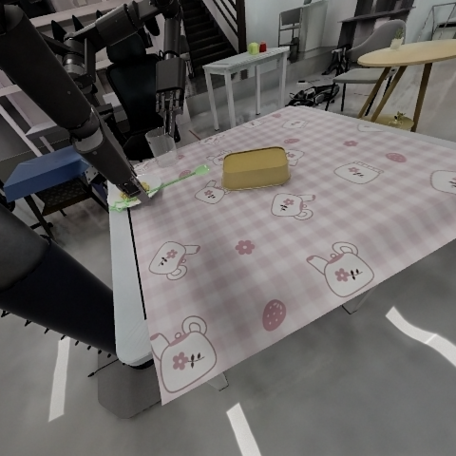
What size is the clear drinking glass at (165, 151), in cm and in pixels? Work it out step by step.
Actual span: about 12.3 cm
Opposite edges: (155, 129), (171, 165)
Span in the image = sqrt((171 - 155)^2 + (165 - 129)^2) = 39 px
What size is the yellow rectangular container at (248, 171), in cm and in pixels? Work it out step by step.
Actual span: about 14.8 cm
Opposite edges: (222, 174), (287, 164)
Span in the image = sqrt((287 - 222)^2 + (174 - 164)^2) = 66 px
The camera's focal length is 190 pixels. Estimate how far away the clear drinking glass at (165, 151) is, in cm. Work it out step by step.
Distance from the camera = focal length * actual span / span in the image = 190 * 12.3 / 39 = 59.9 cm
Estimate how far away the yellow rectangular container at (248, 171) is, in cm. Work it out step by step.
Distance from the camera = focal length * actual span / span in the image = 190 * 14.8 / 66 = 42.6 cm
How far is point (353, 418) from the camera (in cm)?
71.2
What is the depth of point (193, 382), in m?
0.25
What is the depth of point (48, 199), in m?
1.54
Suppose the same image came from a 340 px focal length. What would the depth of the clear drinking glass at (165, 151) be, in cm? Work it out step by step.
Distance from the camera = focal length * actual span / span in the image = 340 * 12.3 / 39 = 107.2 cm
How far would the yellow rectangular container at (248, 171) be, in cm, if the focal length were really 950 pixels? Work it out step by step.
Distance from the camera = focal length * actual span / span in the image = 950 * 14.8 / 66 = 213.0 cm
